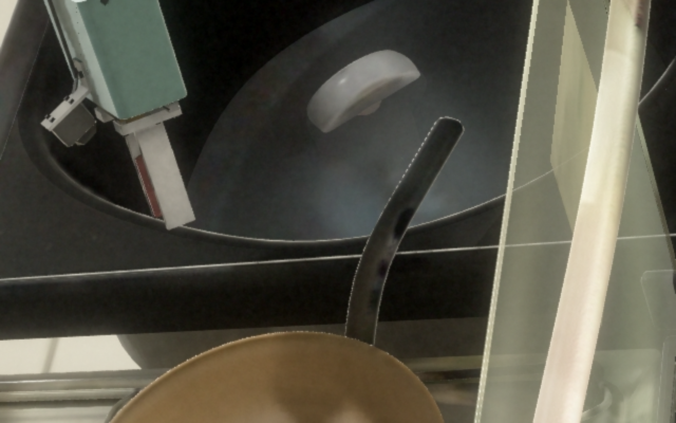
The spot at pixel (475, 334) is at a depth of 1.73 m.
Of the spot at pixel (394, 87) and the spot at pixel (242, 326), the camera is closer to the spot at pixel (242, 326).
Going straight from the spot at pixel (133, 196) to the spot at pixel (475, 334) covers 0.33 m.
